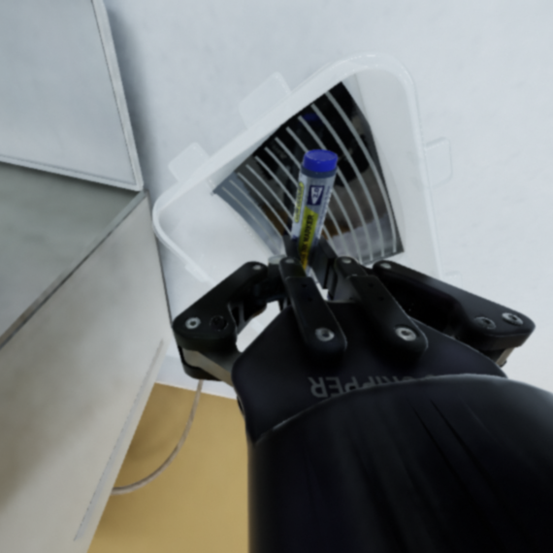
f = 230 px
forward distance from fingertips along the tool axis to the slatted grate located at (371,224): 0.02 m.
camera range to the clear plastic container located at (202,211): 0.16 m.
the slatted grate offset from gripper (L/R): Right: 0.06 m.
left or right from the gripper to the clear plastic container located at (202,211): Left.
